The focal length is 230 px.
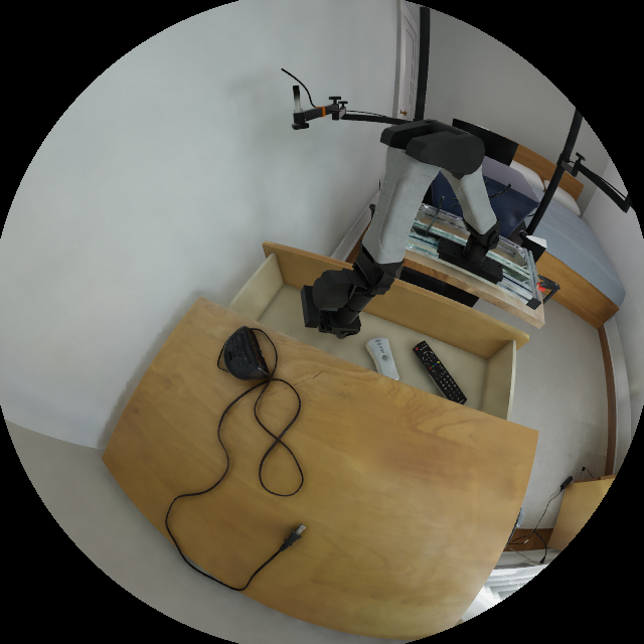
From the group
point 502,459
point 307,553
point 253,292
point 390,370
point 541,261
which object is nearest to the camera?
point 307,553

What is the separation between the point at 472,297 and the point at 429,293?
0.656ft

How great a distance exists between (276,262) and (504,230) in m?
0.790

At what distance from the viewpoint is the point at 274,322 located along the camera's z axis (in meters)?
0.685

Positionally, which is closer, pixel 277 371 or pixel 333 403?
pixel 333 403

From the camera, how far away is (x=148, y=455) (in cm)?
29.7

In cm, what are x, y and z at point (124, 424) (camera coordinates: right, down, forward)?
(-42.4, 21.9, 32.5)

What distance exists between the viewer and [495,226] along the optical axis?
0.367 m

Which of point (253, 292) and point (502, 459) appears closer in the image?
point (502, 459)

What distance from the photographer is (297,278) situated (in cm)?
70.2

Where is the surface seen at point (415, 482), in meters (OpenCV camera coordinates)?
(0.143, 0.246, 0.271)

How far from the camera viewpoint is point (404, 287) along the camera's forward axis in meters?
0.525

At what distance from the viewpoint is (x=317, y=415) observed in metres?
0.342

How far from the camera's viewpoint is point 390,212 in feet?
0.952

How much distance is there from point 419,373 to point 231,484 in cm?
51.5

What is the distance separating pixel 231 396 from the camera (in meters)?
0.362

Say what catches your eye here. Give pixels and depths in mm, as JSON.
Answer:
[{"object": "white remote control", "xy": [379, 353], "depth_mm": 574}, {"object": "black remote control", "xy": [422, 349], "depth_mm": 581}, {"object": "black power cord", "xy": [292, 537], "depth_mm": 220}]

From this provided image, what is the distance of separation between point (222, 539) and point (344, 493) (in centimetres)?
22.3
